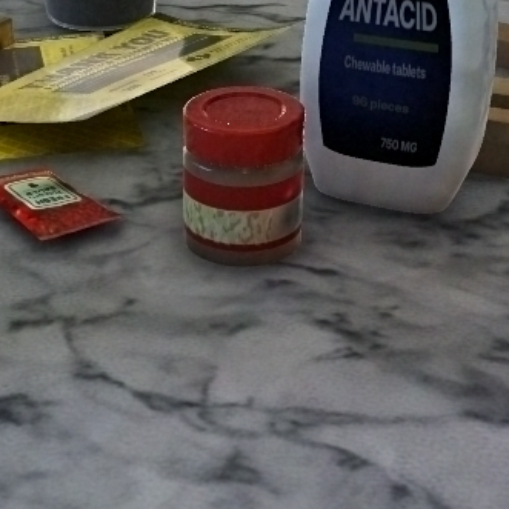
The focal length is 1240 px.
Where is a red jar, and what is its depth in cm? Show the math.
Location: (254, 220)
Opposite edges: (182, 206), (302, 208)
Apparent size = √((302 - 182)² + (208 - 206)²) = 120 px
Physical size ≈ 4.4 cm
Depth = focal length · physical size / apparent size = 1240 · 4.4 / 120 = 45.5 cm
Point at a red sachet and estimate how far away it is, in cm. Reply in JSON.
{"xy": [51, 202], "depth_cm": 48.9}
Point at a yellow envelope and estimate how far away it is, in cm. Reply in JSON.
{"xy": [91, 68], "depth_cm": 60.6}
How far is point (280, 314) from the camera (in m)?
0.43
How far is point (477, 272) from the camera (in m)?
0.45
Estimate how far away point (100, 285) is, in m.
0.45
